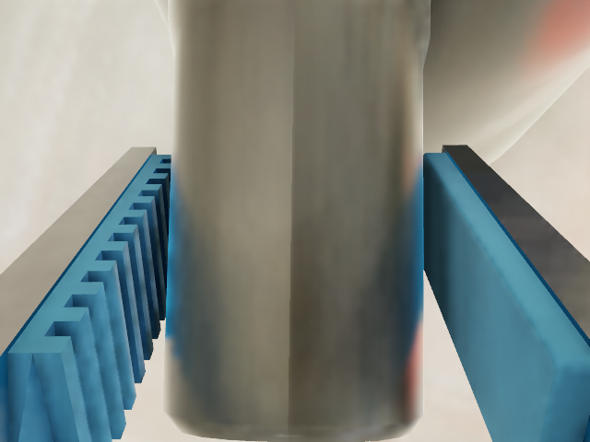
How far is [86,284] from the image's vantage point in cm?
5.1

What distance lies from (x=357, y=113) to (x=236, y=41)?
0.051 ft

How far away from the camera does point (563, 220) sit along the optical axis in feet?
0.749

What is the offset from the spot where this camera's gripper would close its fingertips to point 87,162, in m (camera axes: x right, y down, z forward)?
(-0.080, -0.019, 0.136)

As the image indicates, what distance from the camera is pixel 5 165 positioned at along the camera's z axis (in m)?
0.211

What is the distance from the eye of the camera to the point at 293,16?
6.4cm

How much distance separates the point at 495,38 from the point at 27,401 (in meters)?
0.087

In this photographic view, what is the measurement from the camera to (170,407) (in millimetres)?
64

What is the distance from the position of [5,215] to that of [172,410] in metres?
0.177

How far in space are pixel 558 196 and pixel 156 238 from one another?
7.81 inches

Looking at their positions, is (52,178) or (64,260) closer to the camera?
(64,260)

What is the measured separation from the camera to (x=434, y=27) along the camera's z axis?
0.092 metres

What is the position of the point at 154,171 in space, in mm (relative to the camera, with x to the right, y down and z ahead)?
(-18, -6, 78)

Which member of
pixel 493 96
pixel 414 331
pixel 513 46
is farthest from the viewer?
pixel 493 96

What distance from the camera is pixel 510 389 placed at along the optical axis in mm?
50

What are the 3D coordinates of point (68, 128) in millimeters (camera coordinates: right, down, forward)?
(-85, -35, 222)

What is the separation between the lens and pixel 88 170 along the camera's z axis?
0.225m

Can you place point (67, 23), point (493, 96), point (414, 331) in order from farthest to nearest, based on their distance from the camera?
1. point (67, 23)
2. point (493, 96)
3. point (414, 331)

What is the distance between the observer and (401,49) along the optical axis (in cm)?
6.8

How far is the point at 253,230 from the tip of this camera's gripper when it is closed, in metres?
0.028

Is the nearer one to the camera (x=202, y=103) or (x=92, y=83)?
(x=202, y=103)

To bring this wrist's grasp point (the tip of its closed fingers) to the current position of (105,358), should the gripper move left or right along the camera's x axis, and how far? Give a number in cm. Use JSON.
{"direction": "left", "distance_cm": 1.7}

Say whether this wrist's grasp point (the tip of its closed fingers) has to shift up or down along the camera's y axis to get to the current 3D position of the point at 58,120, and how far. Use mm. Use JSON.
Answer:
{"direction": "up", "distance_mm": 35}

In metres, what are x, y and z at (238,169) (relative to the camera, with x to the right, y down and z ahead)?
(-0.006, -0.005, 0.062)

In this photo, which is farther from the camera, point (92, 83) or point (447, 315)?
point (92, 83)
